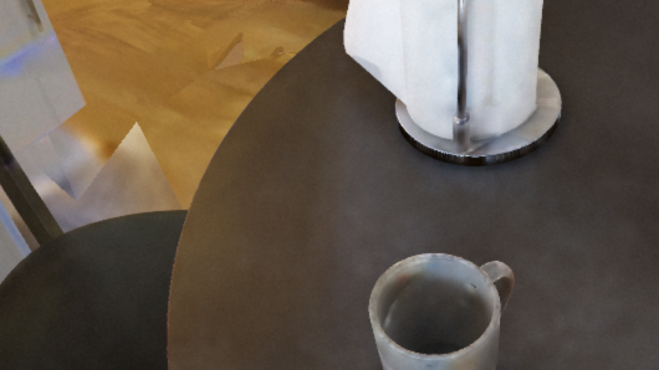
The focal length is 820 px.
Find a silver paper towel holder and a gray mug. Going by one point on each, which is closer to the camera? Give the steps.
Silver paper towel holder: at (536, 138), depth ≈ 78.4 cm
Gray mug: at (454, 335), depth ≈ 63.5 cm
Comparison: 63.5 < 78.4
Closer to the camera: gray mug
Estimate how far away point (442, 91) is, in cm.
75.7
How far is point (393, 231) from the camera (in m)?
0.74
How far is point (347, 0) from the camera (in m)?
2.40
